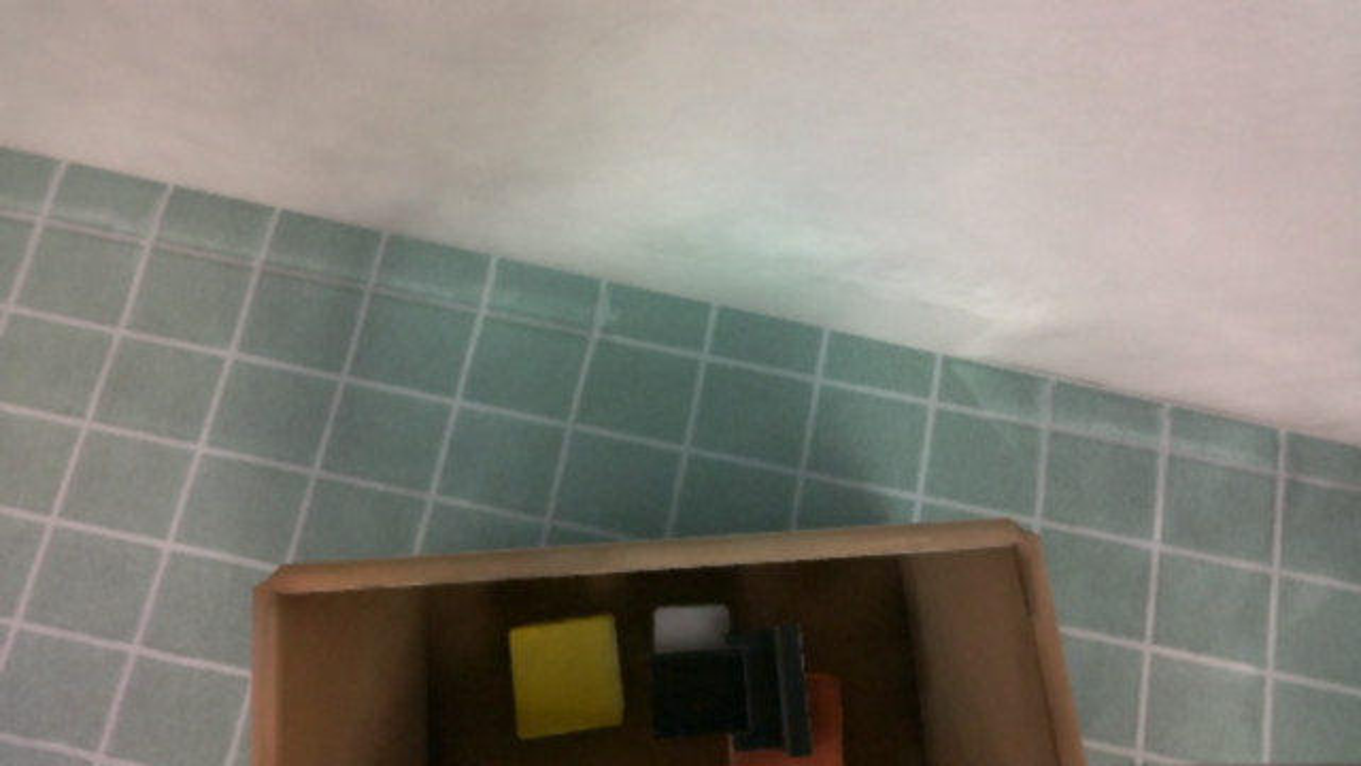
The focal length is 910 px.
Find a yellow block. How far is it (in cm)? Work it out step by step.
Pixel: (577, 692)
Opposite edges: (558, 619), (572, 731)
Span in pixels = √((572 − 558)² + (731 − 619)²) = 113 px
Actual span ≈ 3.6 cm
Depth = focal length × actual span / span in pixels = 910 × 3.6 / 113 = 29.0 cm
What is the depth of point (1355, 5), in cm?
15.1
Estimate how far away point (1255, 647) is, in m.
0.347
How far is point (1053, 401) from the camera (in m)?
0.368
